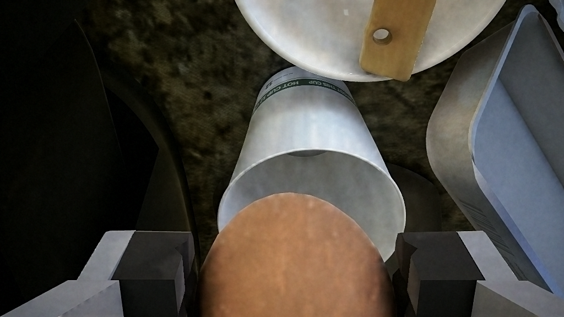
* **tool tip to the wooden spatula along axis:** 0.16 m
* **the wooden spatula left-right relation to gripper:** right
